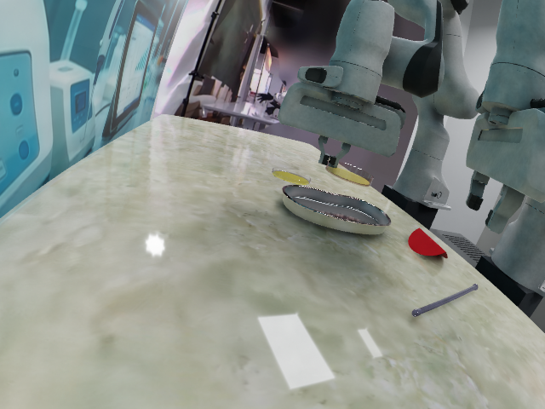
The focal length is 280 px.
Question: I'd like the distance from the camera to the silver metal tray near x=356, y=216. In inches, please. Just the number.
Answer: 19.2

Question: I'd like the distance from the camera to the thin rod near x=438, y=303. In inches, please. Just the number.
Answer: 10.4

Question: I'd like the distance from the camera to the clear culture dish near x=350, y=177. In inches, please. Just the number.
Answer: 16.8

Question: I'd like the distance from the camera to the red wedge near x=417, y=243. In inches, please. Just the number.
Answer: 16.6

